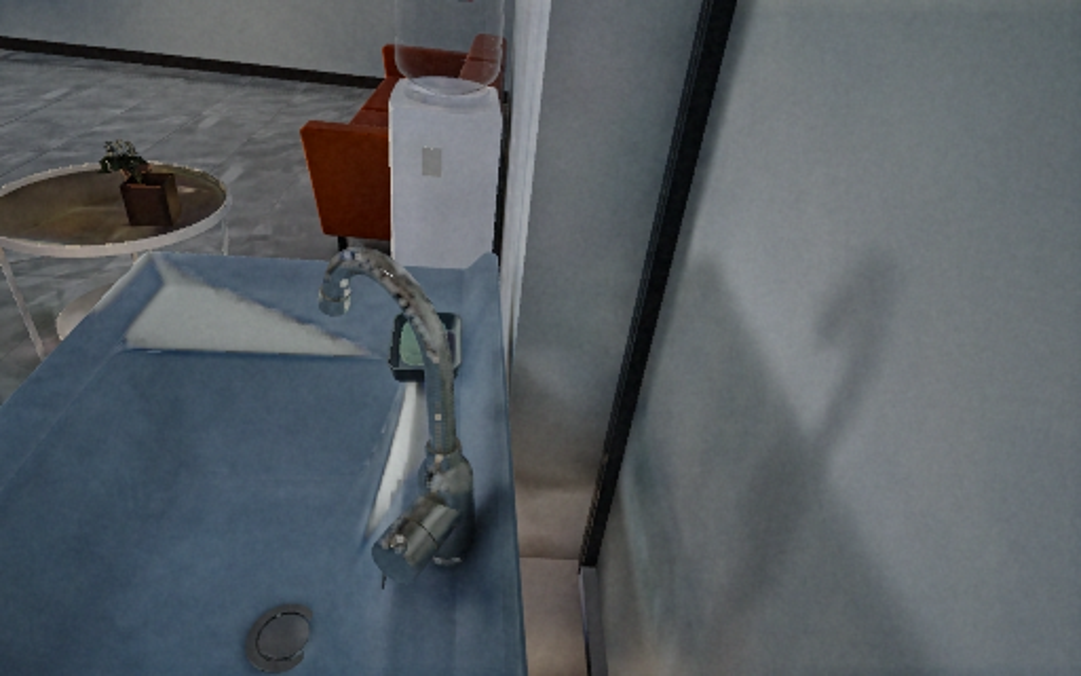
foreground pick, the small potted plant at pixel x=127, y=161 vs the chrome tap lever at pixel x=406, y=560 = The chrome tap lever.
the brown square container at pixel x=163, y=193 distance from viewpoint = 1712 millimeters.
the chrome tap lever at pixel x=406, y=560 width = 47 millimeters.
